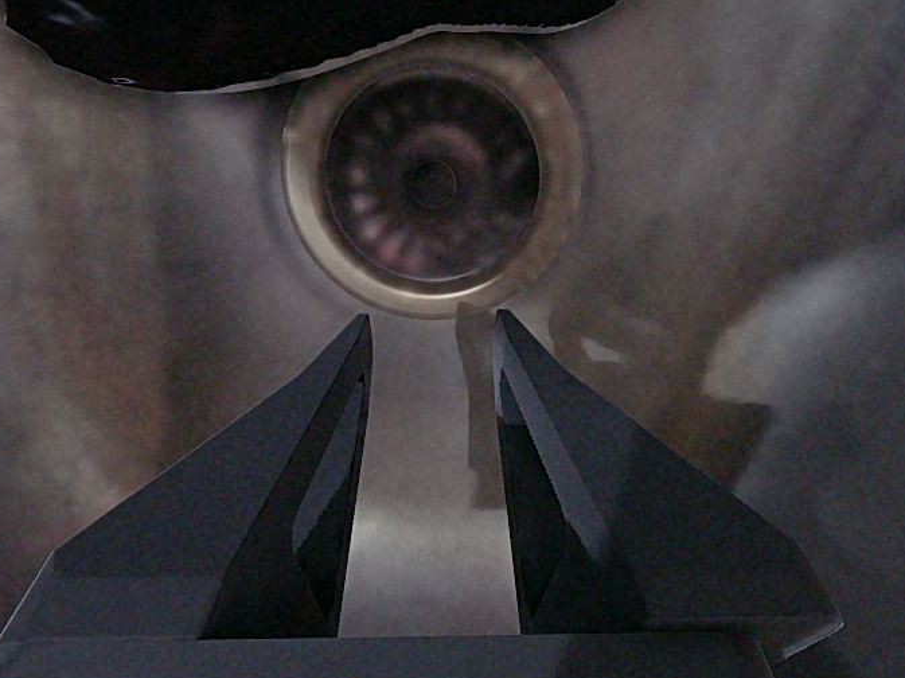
left/right distance from the fingertips to the steel drain strainer
No need to be exact.
left by 0.01 m
the point at (191, 23) less than 0.04 m from the end effector fingertips
1. No 2. Yes
1
How far is it from the fingertips to the point at (483, 406)?
1. 0.09 m 2. 0.05 m
1
Estimate the camera's range to the steel drain strainer.
1. 0.34 m 2. 0.17 m
2
